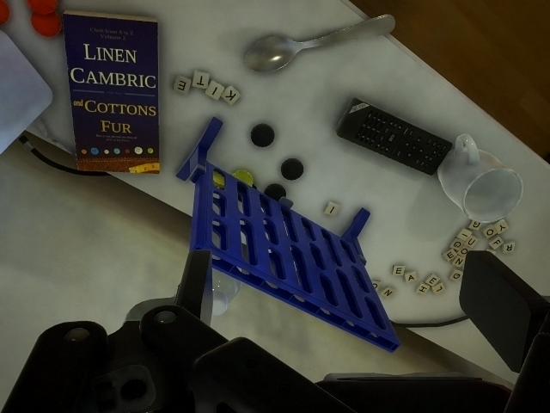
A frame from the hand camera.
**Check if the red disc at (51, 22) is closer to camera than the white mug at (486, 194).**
yes

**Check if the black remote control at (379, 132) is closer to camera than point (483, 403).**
no

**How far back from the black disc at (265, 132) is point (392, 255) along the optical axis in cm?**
12.9

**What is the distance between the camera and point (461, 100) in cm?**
65.5

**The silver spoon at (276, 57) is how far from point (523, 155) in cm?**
40.3

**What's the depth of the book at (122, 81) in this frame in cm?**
56.5

